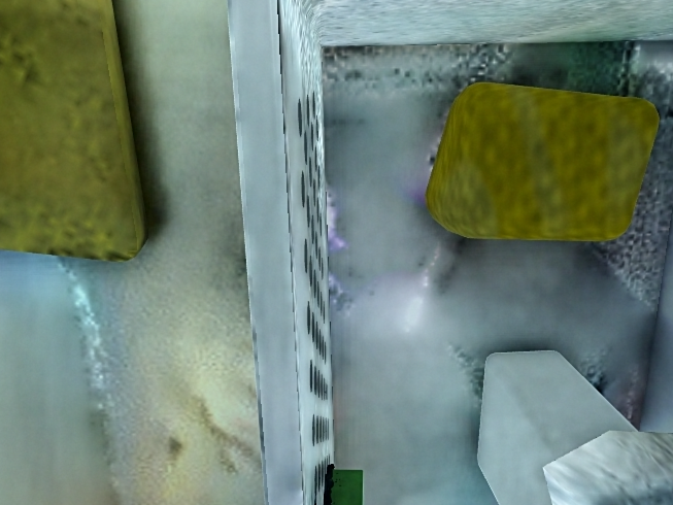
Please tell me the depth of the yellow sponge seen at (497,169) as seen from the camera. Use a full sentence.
The scene depth at the yellow sponge seen at (497,169) is 18.2 cm.
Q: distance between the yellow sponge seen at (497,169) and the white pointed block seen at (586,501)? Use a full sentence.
The yellow sponge seen at (497,169) and the white pointed block seen at (586,501) are 9.5 cm apart.
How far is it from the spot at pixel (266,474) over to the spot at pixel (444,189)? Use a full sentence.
The vector from the spot at pixel (266,474) to the spot at pixel (444,189) has a length of 11.1 cm.
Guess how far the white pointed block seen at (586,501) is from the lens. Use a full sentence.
Measured from the camera, the white pointed block seen at (586,501) is 15.5 cm away.
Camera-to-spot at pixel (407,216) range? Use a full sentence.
The scene depth at the spot at pixel (407,216) is 21.1 cm.
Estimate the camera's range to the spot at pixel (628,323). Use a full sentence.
Measured from the camera, the spot at pixel (628,323) is 23.2 cm away.
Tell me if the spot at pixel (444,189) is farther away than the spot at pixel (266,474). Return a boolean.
true
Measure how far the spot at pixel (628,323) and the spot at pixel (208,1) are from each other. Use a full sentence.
Measured point to point, the spot at pixel (628,323) and the spot at pixel (208,1) are 18.9 cm apart.
